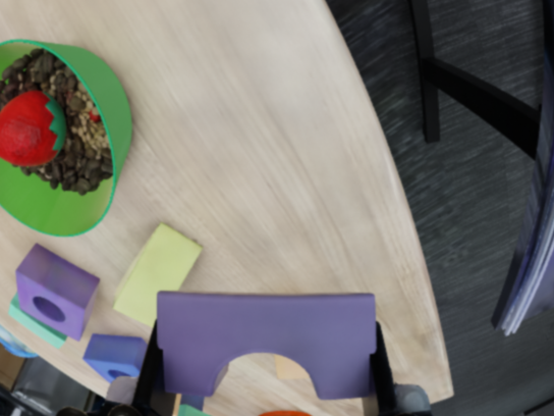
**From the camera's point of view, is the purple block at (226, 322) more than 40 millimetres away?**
yes

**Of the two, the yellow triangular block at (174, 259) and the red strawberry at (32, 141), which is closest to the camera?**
the red strawberry

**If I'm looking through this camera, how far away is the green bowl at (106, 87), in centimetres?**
about 13.7 centimetres

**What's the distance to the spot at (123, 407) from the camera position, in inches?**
about 3.1 inches

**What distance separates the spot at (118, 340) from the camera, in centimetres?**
about 31.5 centimetres

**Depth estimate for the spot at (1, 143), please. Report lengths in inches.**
about 4.9 inches

